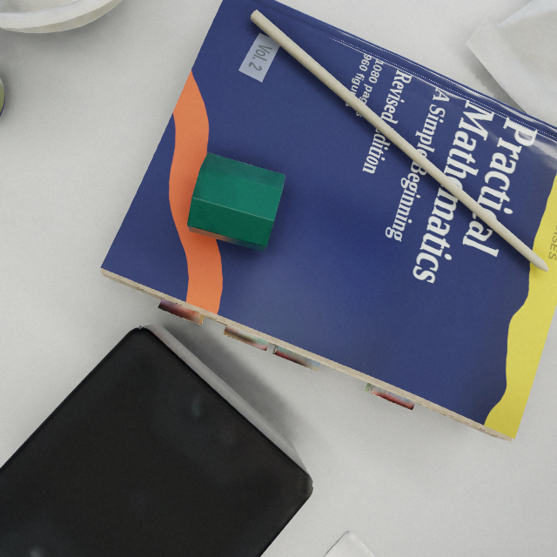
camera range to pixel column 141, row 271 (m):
0.28
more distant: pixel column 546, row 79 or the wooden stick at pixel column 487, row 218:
pixel column 546, row 79
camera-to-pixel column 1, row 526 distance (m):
0.23
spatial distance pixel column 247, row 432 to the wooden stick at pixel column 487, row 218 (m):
0.17
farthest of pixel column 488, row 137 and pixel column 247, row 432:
pixel column 488, row 137
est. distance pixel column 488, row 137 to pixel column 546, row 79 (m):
0.08
